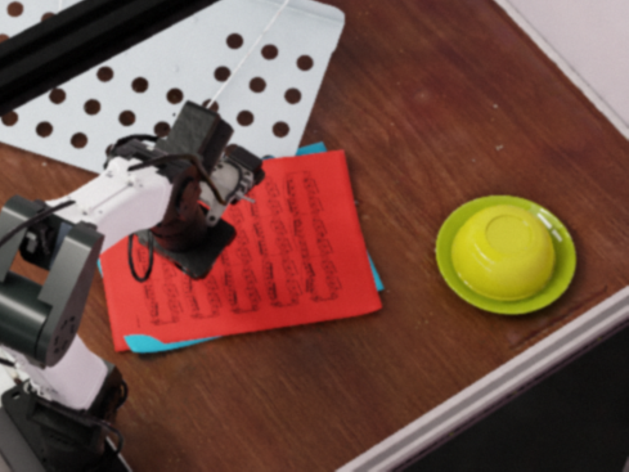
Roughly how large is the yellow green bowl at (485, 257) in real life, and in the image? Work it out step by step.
Physical size ~ 11.0 cm
Edge pixels: (469, 219), (540, 289)
Apparent size = sqrt((540 - 469)**2 + (289 - 219)**2) = 100 px
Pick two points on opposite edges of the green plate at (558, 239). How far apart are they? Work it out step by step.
Physical size ~ 15.5 cm
Edge pixels: (436, 254), (574, 254)
Apparent size = 574 - 436 = 138 px
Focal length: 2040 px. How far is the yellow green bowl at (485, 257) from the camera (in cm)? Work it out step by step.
Distance = focal length * physical size / apparent size = 2040 * 11.0 / 100 = 224.4 cm
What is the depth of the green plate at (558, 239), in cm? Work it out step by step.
Distance = focal length * physical size / apparent size = 2040 * 15.5 / 138 = 229.1 cm
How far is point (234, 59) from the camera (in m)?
2.370
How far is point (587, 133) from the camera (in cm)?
238.8
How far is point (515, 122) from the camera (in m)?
2.395
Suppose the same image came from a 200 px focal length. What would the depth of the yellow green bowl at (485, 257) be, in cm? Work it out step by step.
Distance = focal length * physical size / apparent size = 200 * 11.0 / 100 = 22.0 cm
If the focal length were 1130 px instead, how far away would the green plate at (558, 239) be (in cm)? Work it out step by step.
Distance = focal length * physical size / apparent size = 1130 * 15.5 / 138 = 126.9 cm
